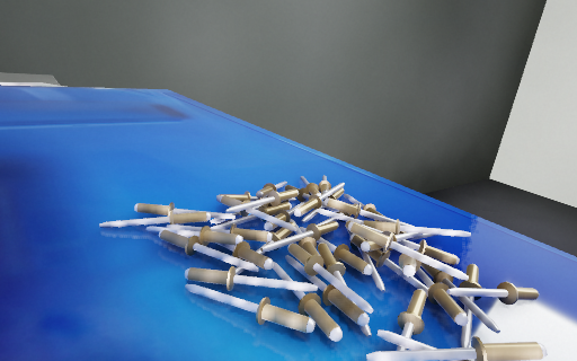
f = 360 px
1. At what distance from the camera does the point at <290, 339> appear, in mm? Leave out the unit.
96
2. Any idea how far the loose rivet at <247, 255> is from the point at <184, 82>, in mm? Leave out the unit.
1231
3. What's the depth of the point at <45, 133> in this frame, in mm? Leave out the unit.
249
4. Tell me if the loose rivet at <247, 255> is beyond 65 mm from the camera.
Yes
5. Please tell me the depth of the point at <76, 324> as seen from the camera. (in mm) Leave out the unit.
93
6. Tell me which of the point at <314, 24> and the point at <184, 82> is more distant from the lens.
point at <314, 24>
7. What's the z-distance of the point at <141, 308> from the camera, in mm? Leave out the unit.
101
